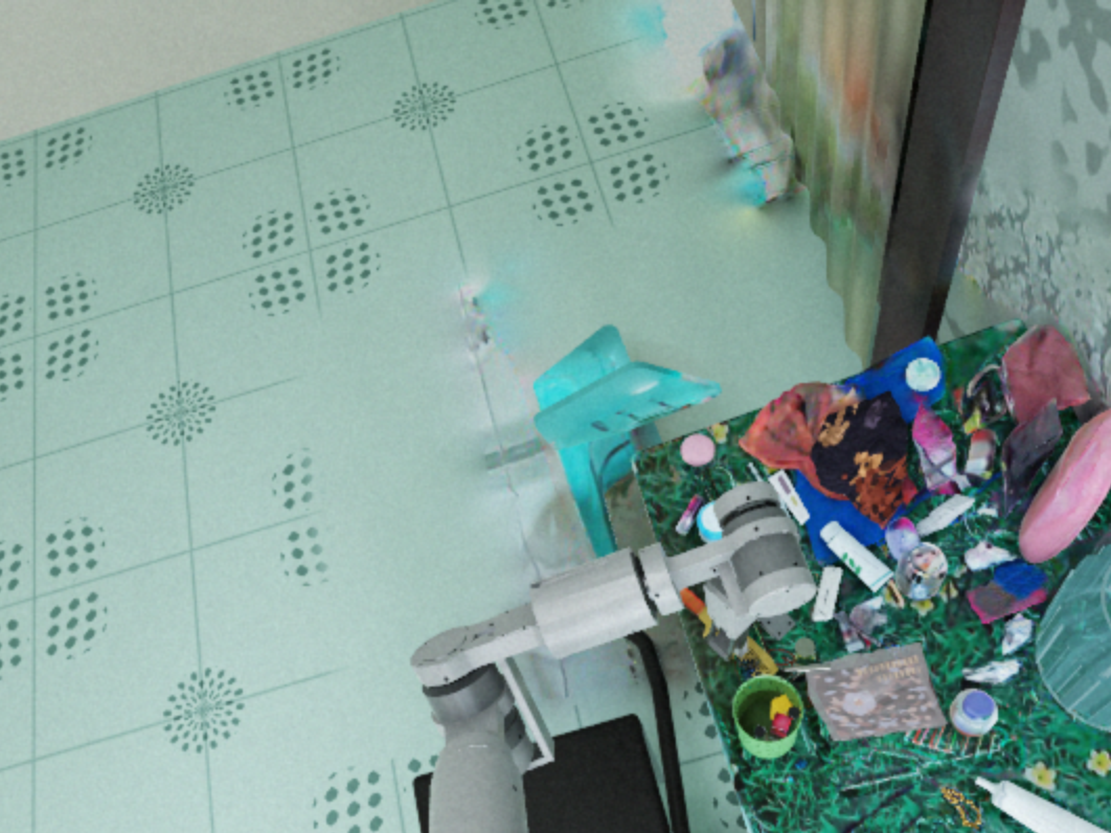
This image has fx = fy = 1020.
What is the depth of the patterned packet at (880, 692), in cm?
126.7
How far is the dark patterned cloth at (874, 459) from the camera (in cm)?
138.6
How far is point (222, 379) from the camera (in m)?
2.63
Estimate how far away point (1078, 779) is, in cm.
121.1
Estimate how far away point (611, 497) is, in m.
2.30
